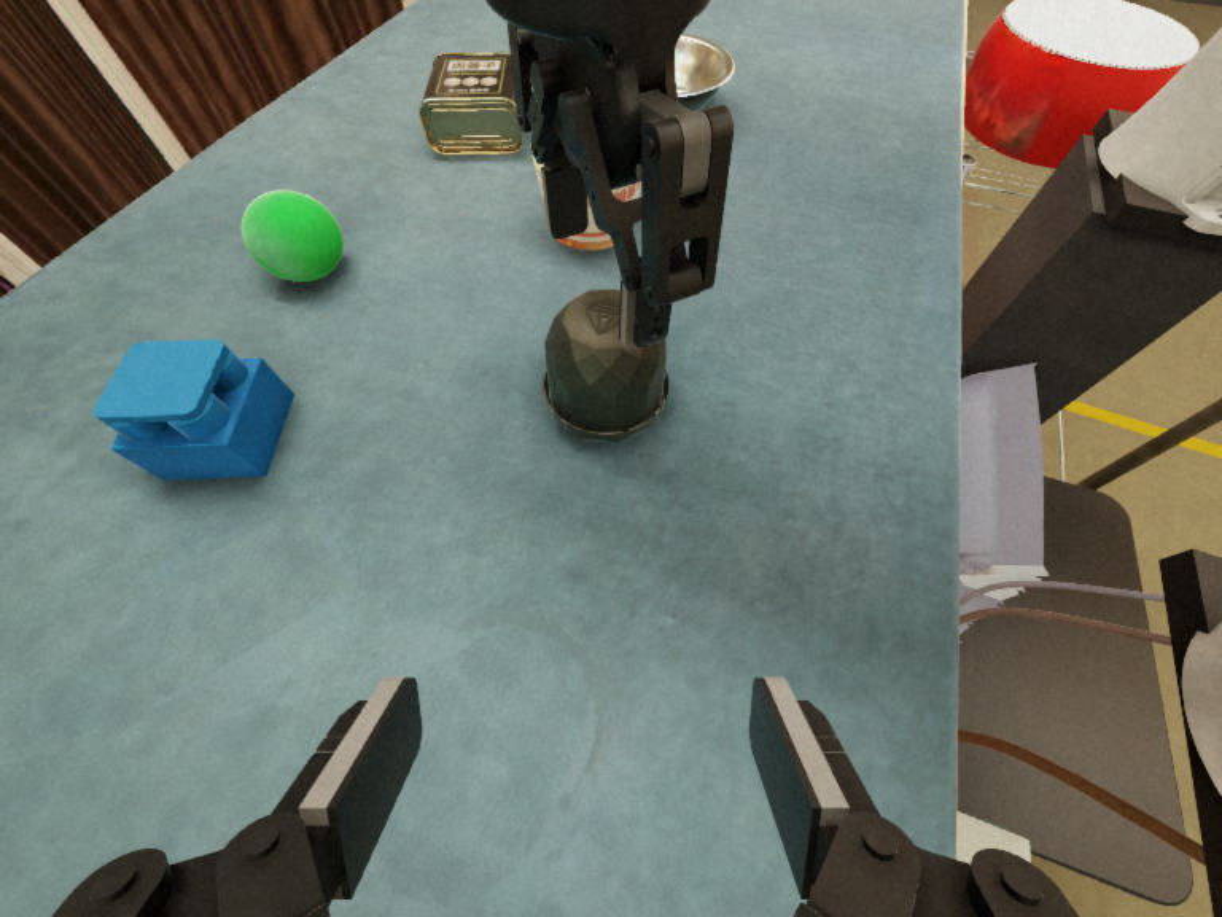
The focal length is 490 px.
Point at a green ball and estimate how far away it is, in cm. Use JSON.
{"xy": [279, 233], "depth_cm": 34.6}
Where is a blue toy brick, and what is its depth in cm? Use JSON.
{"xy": [210, 409], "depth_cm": 26.8}
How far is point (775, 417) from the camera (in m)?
0.328
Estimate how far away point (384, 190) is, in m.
0.454
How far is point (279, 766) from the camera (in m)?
0.229
